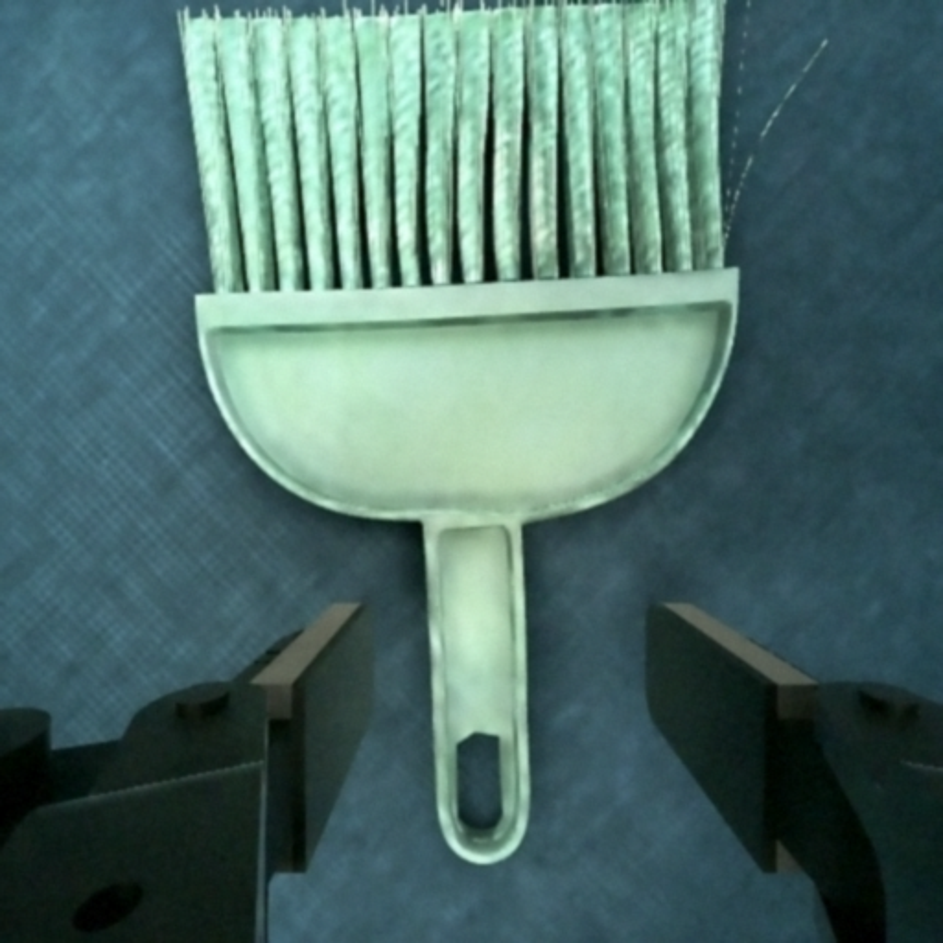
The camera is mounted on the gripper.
(1) What planar nudge makes the fingers point straight at the light green dustpan brush at pixel (391, 415)? Reply in plain English.
Solution: 26 millimeters left and 48 millimeters up, roughly.
(2) Follow the gripper's pointing line: does it get within 35 millimeters of pixel (544, 910)?
Solution: nope
(3) Need to know: does aligning with pixel (579, 908) require a leftward move of the jaws?
Solution: nope
(4) How far across, left or right, is pixel (474, 161) from the jaws? Reply in plain English.
Solution: Probably 7 millimeters left.
